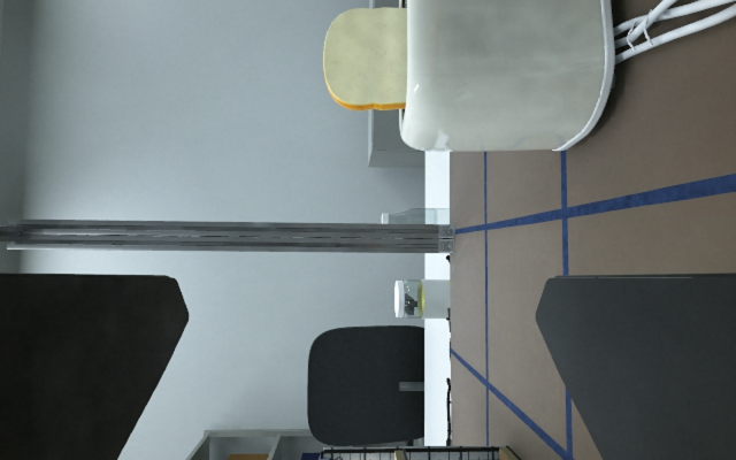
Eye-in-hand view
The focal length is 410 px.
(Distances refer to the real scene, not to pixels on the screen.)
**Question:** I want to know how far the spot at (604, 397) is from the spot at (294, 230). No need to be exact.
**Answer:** ~82 centimeters

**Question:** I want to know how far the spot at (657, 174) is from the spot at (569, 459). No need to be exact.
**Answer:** ~28 centimeters

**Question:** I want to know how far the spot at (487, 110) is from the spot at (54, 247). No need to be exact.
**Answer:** ~89 centimeters

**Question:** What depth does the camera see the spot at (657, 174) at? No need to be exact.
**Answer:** ~29 centimeters

